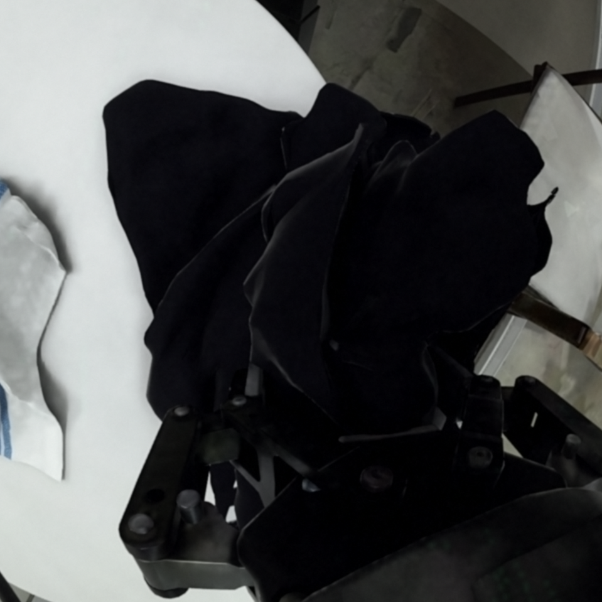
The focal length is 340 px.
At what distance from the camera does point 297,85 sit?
178 millimetres

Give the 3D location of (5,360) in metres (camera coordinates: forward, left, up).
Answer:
(0.170, 0.202, -0.041)

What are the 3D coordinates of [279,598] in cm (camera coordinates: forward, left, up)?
(4.6, 0.3, -5.5)

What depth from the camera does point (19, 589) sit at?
1.915 feet

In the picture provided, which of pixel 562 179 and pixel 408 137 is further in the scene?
pixel 562 179

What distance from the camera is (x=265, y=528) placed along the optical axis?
0.06 meters

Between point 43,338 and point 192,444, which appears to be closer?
point 192,444

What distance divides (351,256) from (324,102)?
0.07 m

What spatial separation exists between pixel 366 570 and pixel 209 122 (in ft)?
0.58

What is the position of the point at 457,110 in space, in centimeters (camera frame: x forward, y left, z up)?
(84.2, -47.9, 56.5)

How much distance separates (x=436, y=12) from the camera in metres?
0.75

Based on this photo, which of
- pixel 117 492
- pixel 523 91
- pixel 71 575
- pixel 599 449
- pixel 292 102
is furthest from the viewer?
pixel 523 91

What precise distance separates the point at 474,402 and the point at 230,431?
7.8 centimetres

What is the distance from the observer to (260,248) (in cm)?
17.0

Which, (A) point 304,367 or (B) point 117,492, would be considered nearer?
(A) point 304,367

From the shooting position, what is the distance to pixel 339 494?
0.06 m

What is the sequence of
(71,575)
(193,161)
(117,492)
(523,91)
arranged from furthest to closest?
1. (523,91)
2. (71,575)
3. (117,492)
4. (193,161)

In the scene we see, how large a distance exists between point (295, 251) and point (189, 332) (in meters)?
0.10

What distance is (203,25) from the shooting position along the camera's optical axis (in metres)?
0.16

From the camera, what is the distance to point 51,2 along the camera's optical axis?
134 millimetres

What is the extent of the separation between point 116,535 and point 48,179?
0.33m

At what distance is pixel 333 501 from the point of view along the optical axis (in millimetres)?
68

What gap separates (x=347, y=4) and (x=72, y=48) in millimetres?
951
